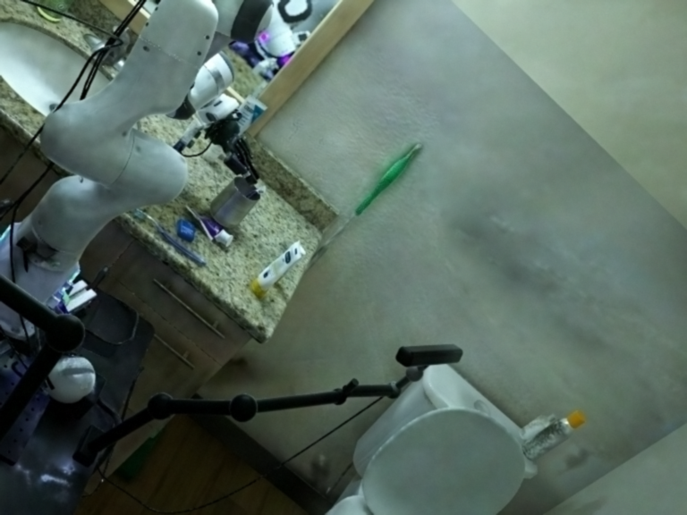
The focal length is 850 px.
Any idea how far the green stick at (382, 183) is from point (452, 31)? I need it in m.
0.43 m
Which is closer to the camera if you compare the white lotion tube at (290, 257) and the green stick at (382, 183)?
The white lotion tube
Report the depth value at point (117, 88). I need it in m.
1.36 m
Which of point (185, 485) or point (522, 99) is the shorter distance from the camera?
Point (522, 99)
How much farther than point (452, 31) is point (360, 294) from the camera? I need it in m.
0.38 m
I want to know how far point (240, 437) is from the camera. I need it in m.
2.80 m
Quick one: depth of point (489, 350)? I need it in m.
2.47 m
